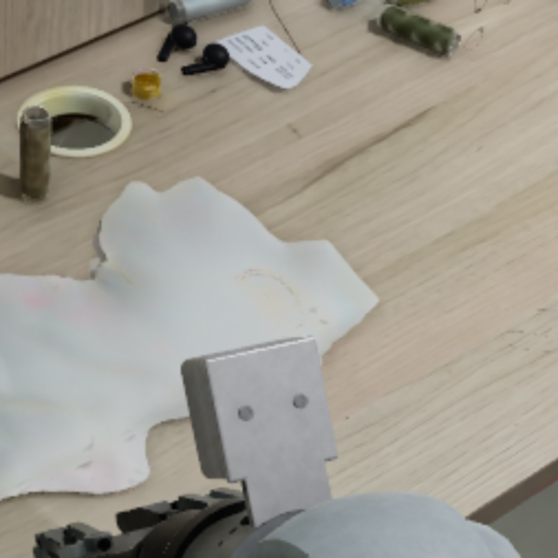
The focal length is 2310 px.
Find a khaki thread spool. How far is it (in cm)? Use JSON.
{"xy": [34, 181], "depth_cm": 139.4}
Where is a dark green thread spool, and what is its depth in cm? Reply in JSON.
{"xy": [440, 34], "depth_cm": 154.7}
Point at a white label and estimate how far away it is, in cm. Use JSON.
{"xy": [250, 54], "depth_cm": 153.6}
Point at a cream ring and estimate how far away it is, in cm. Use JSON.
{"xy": [102, 113], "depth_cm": 149.3}
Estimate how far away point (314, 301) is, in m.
1.36
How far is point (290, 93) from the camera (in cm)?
151.3
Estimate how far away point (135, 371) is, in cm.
130.1
